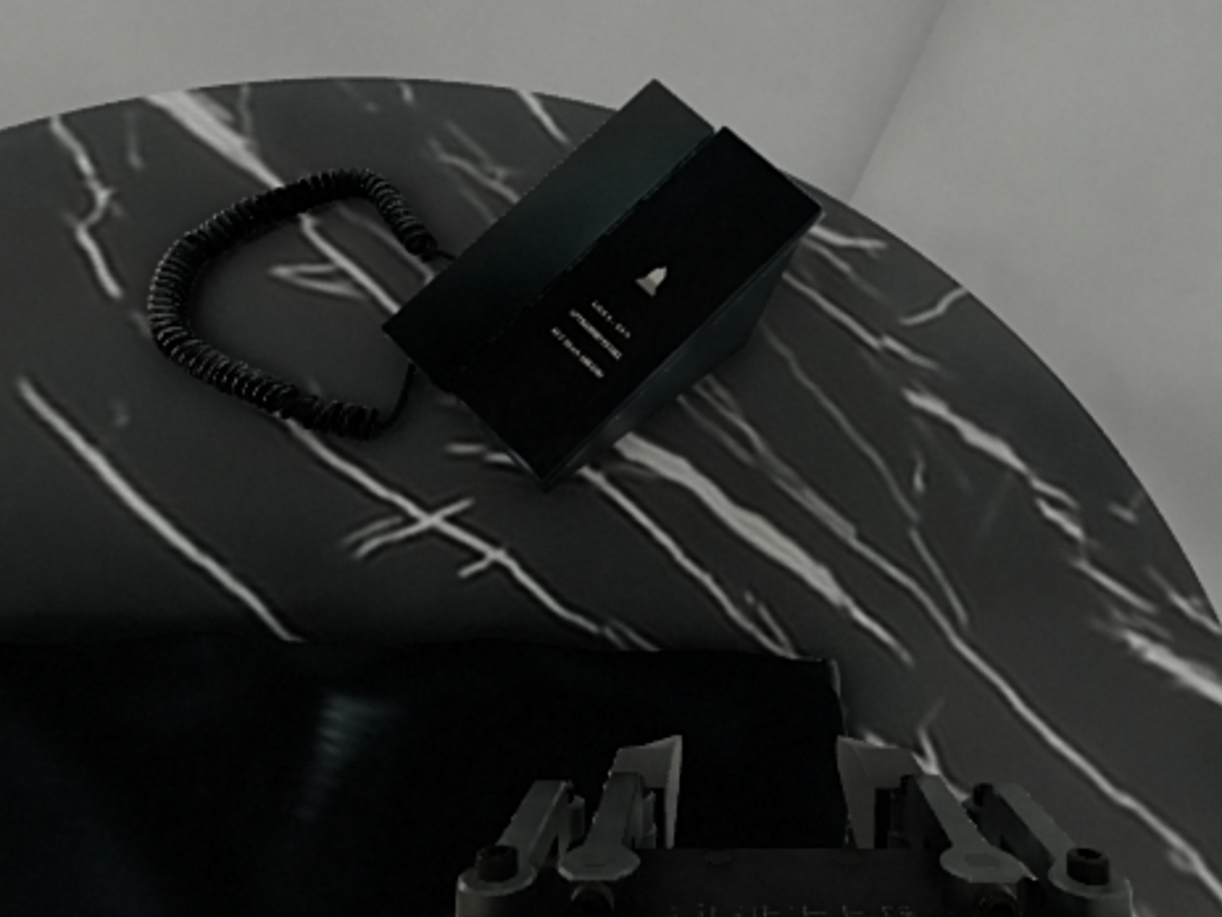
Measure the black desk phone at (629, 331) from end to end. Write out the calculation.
Actual size ≈ 19.4 cm
Edge pixels: (503, 450), (792, 180)
Apparent size = √((792 − 503)² + (450 − 180)²) = 396 px
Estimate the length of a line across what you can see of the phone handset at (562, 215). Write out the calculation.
Actual size ≈ 18.9 cm
Edge pixels: (413, 360), (681, 100)
Apparent size = √((681 − 413)² + (360 − 100)²) = 373 px
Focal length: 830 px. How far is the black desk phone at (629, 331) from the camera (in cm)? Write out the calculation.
Distance = focal length × actual size / apparent size = 830 × 19.4 / 396 = 40.7 cm
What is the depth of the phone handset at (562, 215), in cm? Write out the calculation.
Distance = focal length × actual size / apparent size = 830 × 18.9 / 373 = 42.1 cm
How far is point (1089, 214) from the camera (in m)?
0.771
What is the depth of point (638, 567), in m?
0.400
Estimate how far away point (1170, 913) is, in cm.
37.5
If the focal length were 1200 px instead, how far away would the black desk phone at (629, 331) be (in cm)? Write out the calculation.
Distance = focal length × actual size / apparent size = 1200 × 19.4 / 396 = 58.8 cm
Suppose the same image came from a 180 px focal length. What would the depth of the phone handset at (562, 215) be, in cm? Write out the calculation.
Distance = focal length × actual size / apparent size = 180 × 18.9 / 373 = 9.1 cm
